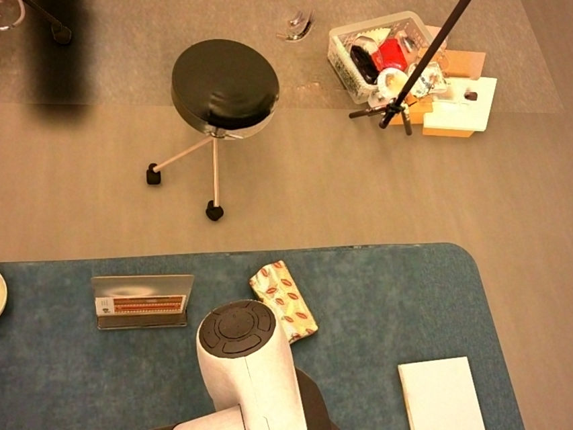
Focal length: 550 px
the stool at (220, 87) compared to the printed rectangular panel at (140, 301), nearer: printed rectangular panel
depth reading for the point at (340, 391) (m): 0.99
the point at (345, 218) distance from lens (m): 2.00
